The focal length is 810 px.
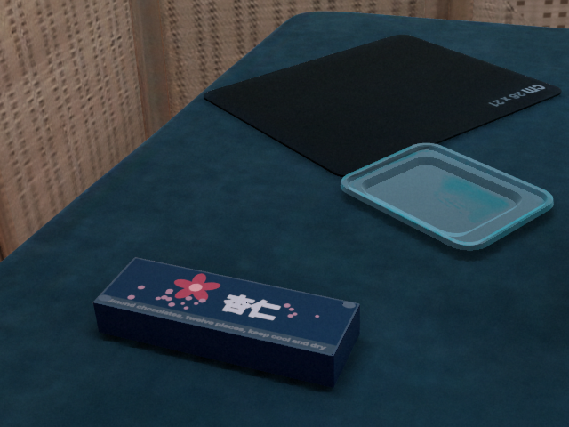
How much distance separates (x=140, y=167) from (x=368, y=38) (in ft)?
1.321

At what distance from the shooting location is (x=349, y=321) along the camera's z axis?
1.609 feet

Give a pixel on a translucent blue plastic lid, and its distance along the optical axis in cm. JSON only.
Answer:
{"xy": [467, 207], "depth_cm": 64.6}

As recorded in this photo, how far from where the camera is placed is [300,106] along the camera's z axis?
82.9cm

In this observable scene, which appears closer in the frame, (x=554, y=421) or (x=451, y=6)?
(x=554, y=421)

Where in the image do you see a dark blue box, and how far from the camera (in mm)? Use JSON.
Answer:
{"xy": [278, 343], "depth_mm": 476}

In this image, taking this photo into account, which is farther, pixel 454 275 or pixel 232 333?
pixel 454 275

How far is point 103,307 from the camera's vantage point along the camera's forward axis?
0.516 metres

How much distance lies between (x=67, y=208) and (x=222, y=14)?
2.095 feet

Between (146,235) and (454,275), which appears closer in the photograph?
(454,275)

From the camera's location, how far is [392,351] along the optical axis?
50.5 centimetres

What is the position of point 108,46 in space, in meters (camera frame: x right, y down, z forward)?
(-0.251, -0.239, 1.164)

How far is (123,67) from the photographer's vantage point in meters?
1.219

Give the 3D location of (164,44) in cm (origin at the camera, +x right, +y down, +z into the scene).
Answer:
(-18.9, -26.6, 127.7)

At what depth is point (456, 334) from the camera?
51.6 centimetres

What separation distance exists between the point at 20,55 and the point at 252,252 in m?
0.490

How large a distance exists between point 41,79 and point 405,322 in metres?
0.642

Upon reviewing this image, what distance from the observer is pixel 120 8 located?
1.190 metres

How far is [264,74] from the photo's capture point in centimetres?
91.8
